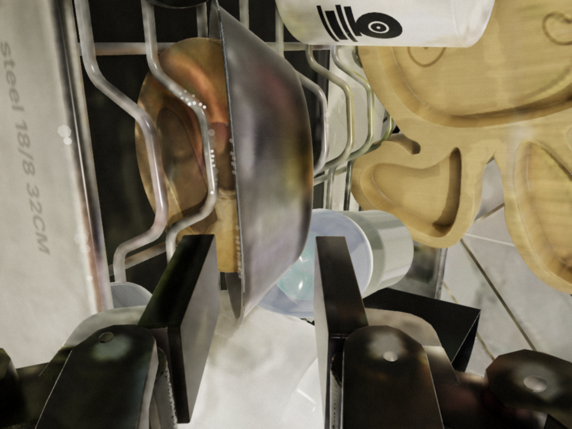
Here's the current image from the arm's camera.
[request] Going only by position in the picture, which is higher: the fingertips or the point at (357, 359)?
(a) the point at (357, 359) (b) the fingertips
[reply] b
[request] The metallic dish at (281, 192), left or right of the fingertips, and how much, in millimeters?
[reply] 4 millimeters right
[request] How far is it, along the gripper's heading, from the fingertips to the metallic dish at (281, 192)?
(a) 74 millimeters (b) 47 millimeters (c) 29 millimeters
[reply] b
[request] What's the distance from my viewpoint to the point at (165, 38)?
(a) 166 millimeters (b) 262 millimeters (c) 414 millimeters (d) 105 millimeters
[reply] b
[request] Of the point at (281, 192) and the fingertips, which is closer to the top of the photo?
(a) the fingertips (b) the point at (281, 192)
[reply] b
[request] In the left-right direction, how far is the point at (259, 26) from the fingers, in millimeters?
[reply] 13 millimeters left
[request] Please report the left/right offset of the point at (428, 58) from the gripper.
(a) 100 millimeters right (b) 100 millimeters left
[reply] a
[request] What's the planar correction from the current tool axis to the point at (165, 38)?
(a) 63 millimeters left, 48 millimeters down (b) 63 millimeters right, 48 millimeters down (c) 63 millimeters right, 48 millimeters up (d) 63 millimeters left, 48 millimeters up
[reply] d
